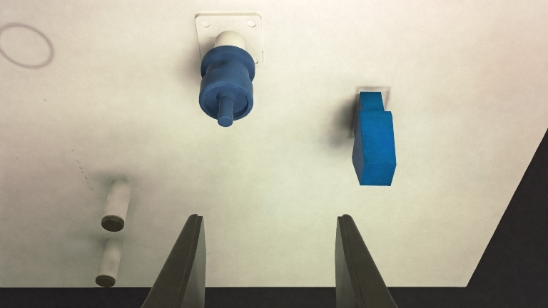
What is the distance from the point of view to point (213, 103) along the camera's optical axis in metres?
0.140

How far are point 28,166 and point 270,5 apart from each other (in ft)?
0.348

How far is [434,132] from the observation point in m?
0.183

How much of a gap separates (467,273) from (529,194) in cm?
5.1

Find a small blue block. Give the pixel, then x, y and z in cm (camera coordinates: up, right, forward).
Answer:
(372, 126), at (0.8, 2.8, 15.9)

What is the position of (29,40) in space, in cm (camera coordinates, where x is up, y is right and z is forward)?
(3.1, -6.8, 15.5)

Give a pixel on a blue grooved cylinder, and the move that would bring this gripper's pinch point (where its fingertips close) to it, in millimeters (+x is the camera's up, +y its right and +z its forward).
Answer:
(220,83), offset (35, -12, 9)

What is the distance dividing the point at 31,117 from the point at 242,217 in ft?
0.276

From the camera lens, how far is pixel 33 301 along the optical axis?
0.283 meters

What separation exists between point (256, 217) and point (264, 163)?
32mm

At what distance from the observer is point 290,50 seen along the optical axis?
0.519 ft

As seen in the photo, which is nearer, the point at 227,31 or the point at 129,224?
the point at 227,31

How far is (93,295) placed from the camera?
10.98 inches

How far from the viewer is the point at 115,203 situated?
0.632 feet

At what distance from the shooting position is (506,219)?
0.231 metres

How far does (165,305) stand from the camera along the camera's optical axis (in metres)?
0.097

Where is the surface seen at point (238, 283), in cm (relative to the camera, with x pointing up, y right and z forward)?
(-5.9, -1.6, 25.7)

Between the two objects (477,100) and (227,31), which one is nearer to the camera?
(227,31)
